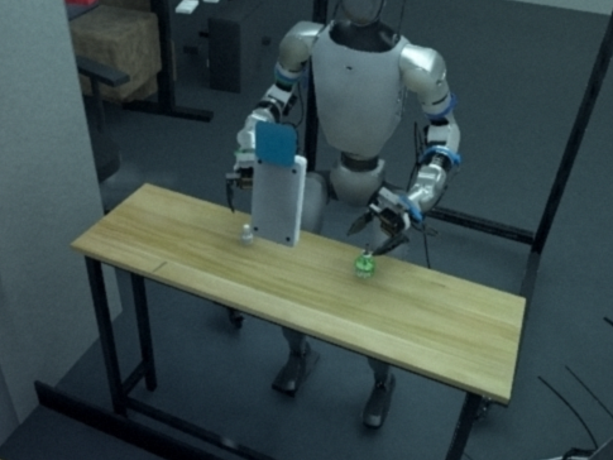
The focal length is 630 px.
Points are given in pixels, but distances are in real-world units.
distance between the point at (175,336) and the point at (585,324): 1.45 m
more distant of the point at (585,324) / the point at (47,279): The point at (585,324)
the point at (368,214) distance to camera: 1.38 m
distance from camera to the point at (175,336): 2.12 m
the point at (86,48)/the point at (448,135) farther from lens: The point at (86,48)
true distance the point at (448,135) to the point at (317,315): 0.51 m
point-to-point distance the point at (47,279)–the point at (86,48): 1.48 m
